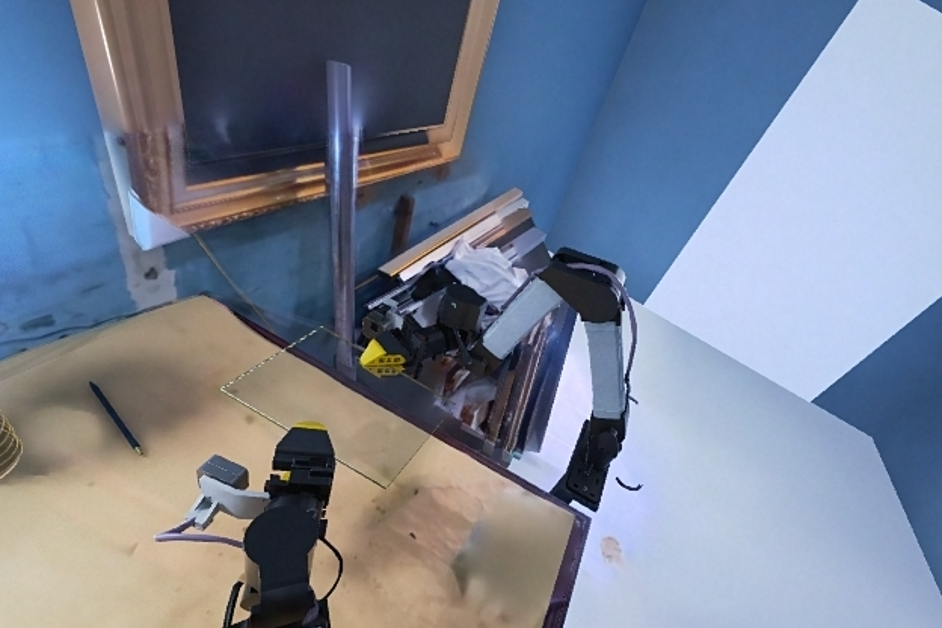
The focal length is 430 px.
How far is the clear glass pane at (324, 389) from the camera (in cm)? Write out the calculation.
Actual size ≈ 25.5 cm
Edge pixels: (270, 357), (420, 446)
Apparent size = √((420 − 270)² + (446 − 357)²) = 174 px
Distance from the camera = focal length × actual size ÷ apparent size = 430 × 25.5 ÷ 174 = 63.0 cm
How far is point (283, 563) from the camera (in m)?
0.365
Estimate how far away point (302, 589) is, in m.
0.376
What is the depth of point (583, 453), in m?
0.865
